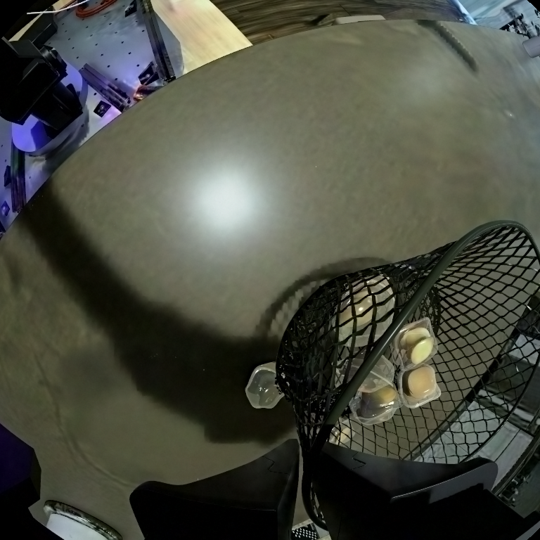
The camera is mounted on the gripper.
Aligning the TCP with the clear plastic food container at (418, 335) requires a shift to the right.
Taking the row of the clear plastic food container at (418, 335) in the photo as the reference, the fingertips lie below it.
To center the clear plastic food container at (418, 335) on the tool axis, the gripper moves 9.4cm right and 3.9cm up.
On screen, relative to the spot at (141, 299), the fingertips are lower.
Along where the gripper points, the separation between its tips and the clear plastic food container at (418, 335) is 7.1cm.
